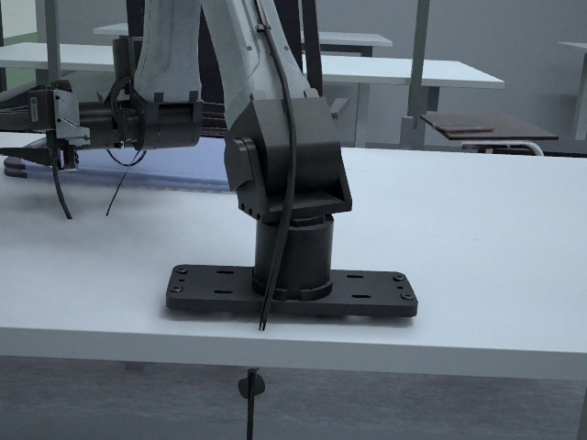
How long would a straight line from the blue cutting board at (182,185) to pixel (216,34) be? Tell me briefly.

roughly 327 millimeters

Is pixel (46,75) or the blue cutting board at (182,185) the nearer one? Answer in a sentence.

The blue cutting board at (182,185) is the nearer one.

What is the direct line distance between pixel (236,137) and pixel (269,214)? Answer in a sentence.

I get 68 millimeters.

What's the 3D distance pixel (513,225) to pixel (46,75)? Tell me briefly.

Straight line: 2034 millimeters.

